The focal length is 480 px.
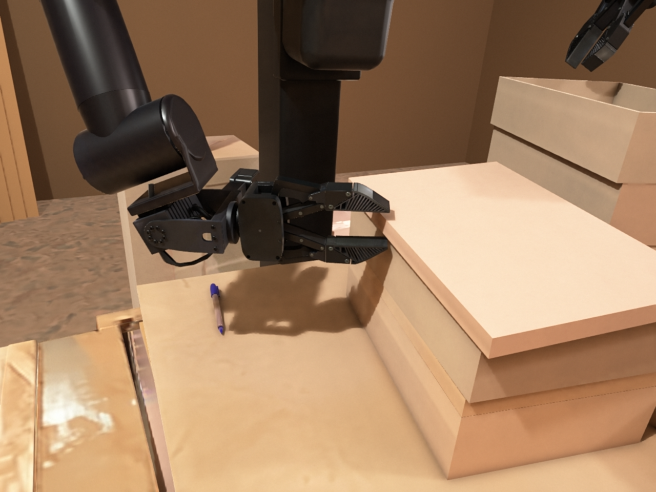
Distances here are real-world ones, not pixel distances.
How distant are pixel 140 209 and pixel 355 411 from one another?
329 mm

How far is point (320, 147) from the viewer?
1.143 meters

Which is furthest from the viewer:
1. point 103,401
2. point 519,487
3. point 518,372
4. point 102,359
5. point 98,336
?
point 98,336

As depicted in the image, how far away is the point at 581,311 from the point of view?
1.301 feet

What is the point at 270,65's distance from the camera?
108.9cm

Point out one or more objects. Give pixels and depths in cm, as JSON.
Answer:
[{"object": "beige box", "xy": [523, 428], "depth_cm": 46.6}]

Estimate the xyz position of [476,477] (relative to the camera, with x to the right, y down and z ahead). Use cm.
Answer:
(14.7, 22.9, 47.7)

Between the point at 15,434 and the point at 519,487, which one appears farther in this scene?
the point at 15,434

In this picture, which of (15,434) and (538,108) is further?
(538,108)

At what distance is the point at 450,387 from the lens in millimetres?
453

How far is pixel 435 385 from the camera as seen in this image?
484 millimetres

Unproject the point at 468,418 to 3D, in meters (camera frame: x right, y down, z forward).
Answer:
(0.128, 0.157, 0.440)

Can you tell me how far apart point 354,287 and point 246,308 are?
0.544 ft

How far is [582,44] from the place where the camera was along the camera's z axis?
2.829ft

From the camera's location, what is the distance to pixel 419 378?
521 millimetres

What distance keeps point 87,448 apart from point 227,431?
14.5cm

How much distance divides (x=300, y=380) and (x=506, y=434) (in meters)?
0.242

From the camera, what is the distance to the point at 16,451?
488mm
